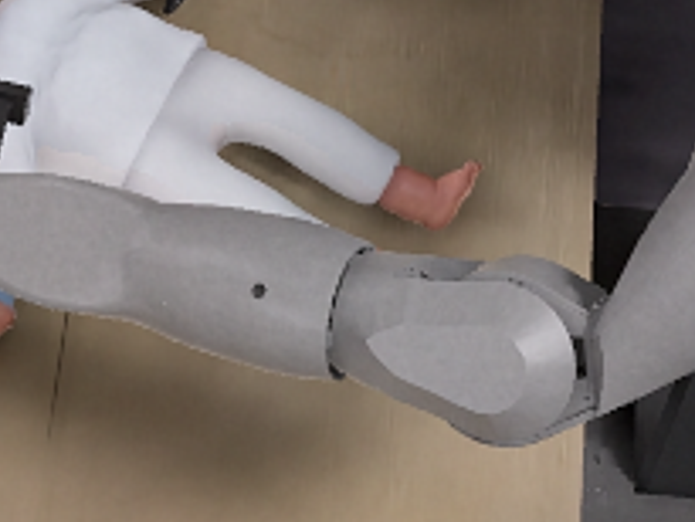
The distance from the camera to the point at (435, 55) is 2.5 m.
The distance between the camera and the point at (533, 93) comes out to 2.5 m.
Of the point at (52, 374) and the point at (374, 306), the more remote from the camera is the point at (52, 374).
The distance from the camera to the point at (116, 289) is 2.0 m.
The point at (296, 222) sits 2.0 m from the camera.
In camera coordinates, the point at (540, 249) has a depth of 2.4 m.
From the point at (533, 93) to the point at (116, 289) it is 0.6 m.
